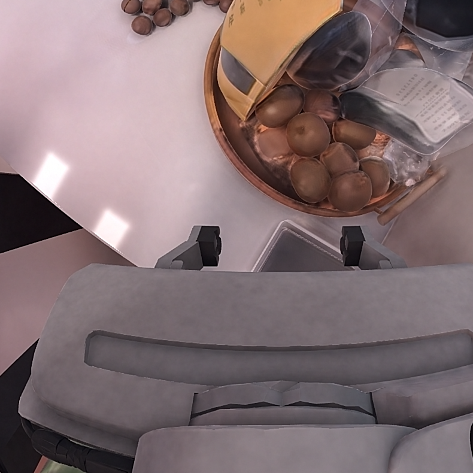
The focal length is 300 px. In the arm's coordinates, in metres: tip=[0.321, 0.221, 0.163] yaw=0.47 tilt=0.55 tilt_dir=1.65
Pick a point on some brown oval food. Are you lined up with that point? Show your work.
Brown oval food: pixel (312, 135)
Where the gripper would land: (247, 215)
Error right in the picture ≈ 0.054 m
Error up in the picture ≈ 0.078 m
Picture right, in the arm's axes = (cos(yaw), sin(yaw)) = (cos(0.47), sin(0.47)) = (0.892, 0.453)
Picture up, in the arm's axes = (-sin(yaw), cos(yaw)) = (-0.453, 0.892)
Move = error right * picture right + error up * picture up = 0.054 * (0.892, 0.453) + 0.078 * (-0.453, 0.892) = (0.013, 0.094) m
Target = tip + move = (0.321, 0.221) + (0.013, 0.094) = (0.334, 0.315) m
Length of the move = sqrt(0.013^2 + 0.094^2) = 0.095 m
Lined up (within 0.02 m)? 0.095 >= 0.02, so no
